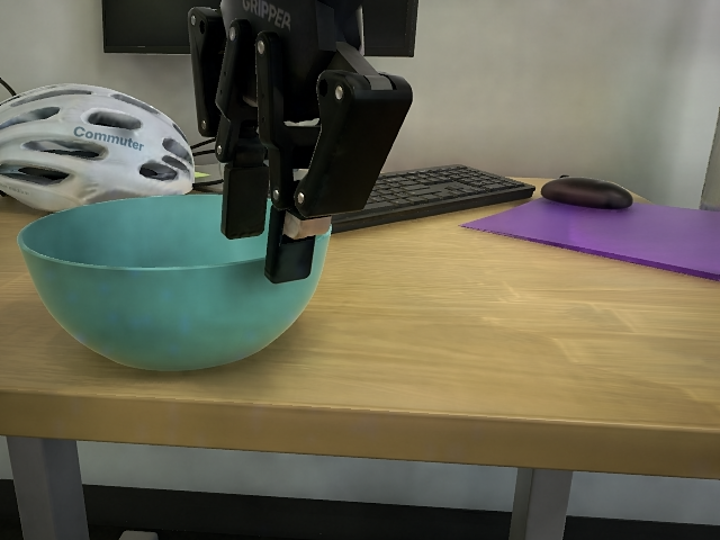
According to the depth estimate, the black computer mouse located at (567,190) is 73.8 cm from the camera.
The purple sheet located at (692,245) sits 57.4 cm from the camera.
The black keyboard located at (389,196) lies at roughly 69.3 cm from the camera.
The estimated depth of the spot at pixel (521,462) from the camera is 30.2 cm.
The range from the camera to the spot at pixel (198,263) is 43.6 cm.
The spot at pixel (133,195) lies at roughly 67.9 cm from the camera.
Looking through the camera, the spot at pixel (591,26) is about 91.7 cm away.
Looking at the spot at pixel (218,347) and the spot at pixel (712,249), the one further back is the spot at pixel (712,249).
